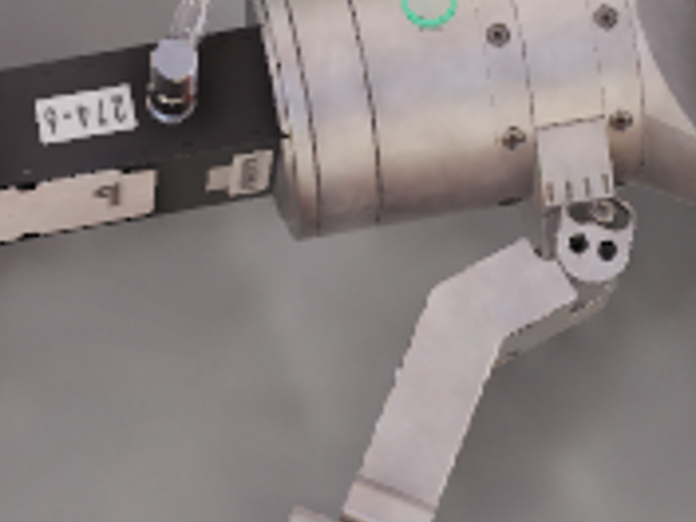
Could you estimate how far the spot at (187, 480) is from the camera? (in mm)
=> Depth: 867 millimeters.
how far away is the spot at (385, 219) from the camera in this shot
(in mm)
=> About 800 millimeters from the camera.
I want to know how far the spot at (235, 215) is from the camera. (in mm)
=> The spot at (235, 215) sits about 886 millimeters away.
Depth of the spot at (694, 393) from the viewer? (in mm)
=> Its depth is about 888 millimeters.
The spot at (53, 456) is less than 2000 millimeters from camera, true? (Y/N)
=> Y.
